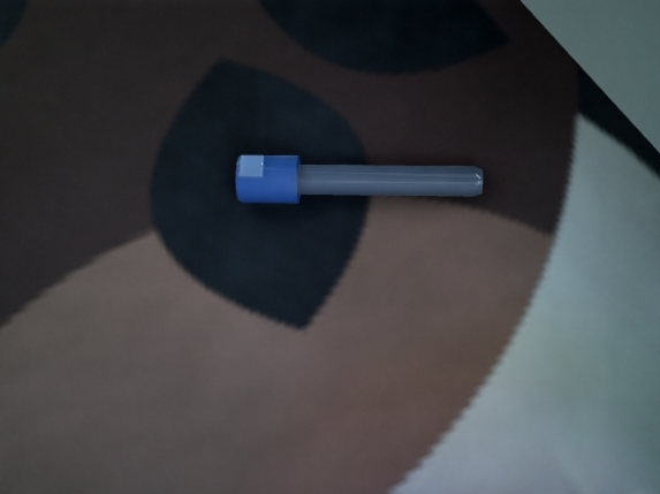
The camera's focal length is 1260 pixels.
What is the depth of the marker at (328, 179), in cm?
62.0
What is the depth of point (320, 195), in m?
0.639
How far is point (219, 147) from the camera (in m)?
0.657
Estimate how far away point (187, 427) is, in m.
0.593
